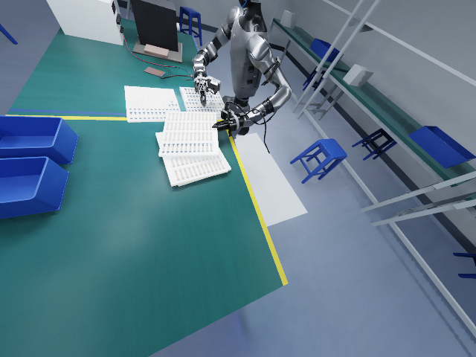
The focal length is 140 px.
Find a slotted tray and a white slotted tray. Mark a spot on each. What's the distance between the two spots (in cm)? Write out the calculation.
Slotted tray: pixel (199, 134), depth ~ 58.2 cm
White slotted tray: pixel (151, 100), depth ~ 65.8 cm
Gap across the image ~ 30.6 cm
Depth gap = 65.8 - 58.2 = 7.6 cm
Distance = sqrt(gap across the image**2 + depth gap**2) = sqrt(30.6**2 + 7.6**2) = 31.5 cm
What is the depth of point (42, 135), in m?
0.448
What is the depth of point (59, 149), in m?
0.394
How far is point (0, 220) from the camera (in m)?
0.331
